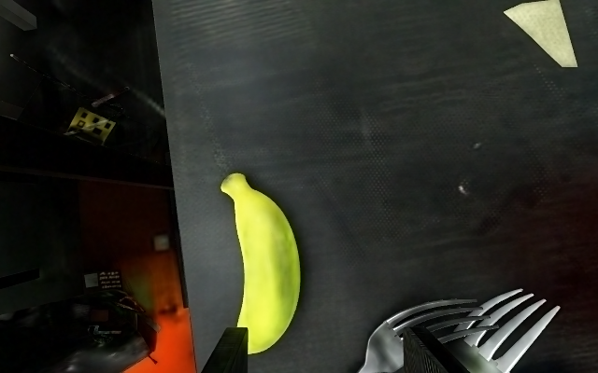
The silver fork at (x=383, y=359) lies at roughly 120 mm from the camera.
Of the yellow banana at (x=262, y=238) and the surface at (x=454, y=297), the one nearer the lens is the yellow banana at (x=262, y=238).
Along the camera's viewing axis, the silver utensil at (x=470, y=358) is 109 mm out.
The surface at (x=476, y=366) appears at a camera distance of 106 mm.
